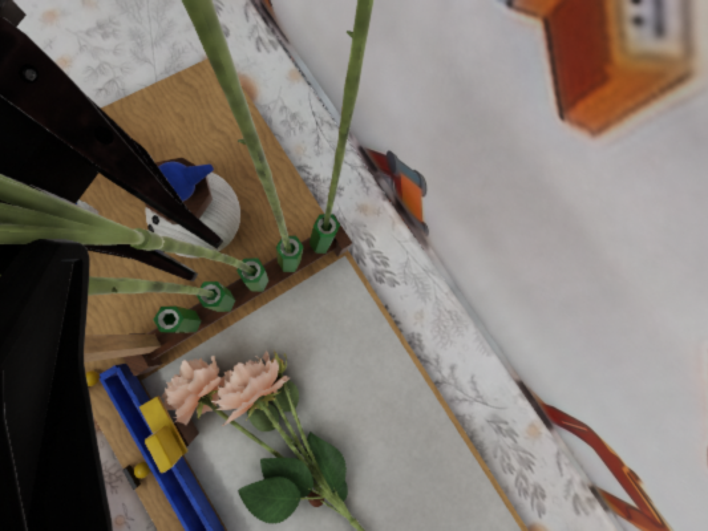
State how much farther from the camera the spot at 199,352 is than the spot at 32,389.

30.0 centimeters

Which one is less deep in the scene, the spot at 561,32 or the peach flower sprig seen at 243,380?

the spot at 561,32

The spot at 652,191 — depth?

21.7 centimeters

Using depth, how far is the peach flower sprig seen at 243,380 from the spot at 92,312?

16.9 centimeters

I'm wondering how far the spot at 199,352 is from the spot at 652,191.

36.8 centimeters

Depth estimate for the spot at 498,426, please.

43.0 centimeters

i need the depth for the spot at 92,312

36.8 centimeters

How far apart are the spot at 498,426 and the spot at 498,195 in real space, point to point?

25.4 centimeters

